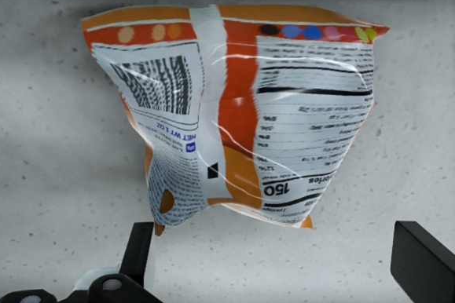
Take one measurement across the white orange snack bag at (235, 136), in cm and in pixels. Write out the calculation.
Physical size ≈ 8.9 cm
Opposite edges: (235, 4), (235, 210)
Size in the image = 210 − 4 = 206 px
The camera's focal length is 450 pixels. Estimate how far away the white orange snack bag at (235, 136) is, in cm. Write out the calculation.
Distance from the camera = focal length × physical size ÷ size in the image = 450 × 8.9 ÷ 206 = 19.4 cm
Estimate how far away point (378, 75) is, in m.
0.225
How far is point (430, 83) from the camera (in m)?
0.228
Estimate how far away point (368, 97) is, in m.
0.181
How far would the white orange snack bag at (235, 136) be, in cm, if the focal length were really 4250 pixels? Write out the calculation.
Distance from the camera = focal length × physical size ÷ size in the image = 4250 × 8.9 ÷ 206 = 183.6 cm
